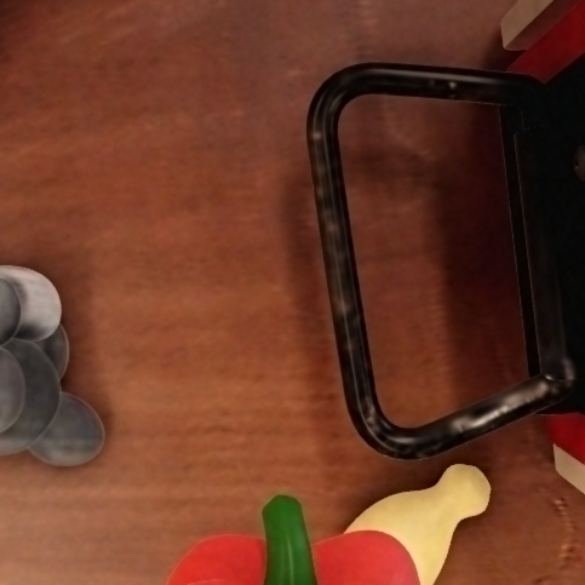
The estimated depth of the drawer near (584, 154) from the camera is 190 millimeters.
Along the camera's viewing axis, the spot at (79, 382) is 251 millimeters out.
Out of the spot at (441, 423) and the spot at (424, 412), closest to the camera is the spot at (441, 423).
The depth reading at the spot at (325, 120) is 208 millimeters.
